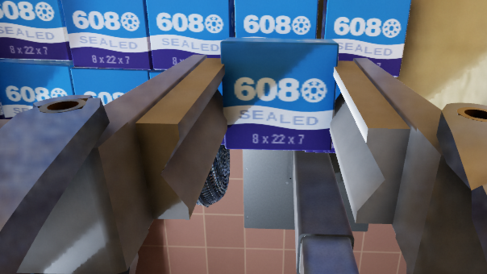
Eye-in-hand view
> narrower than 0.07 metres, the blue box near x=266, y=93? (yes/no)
Yes
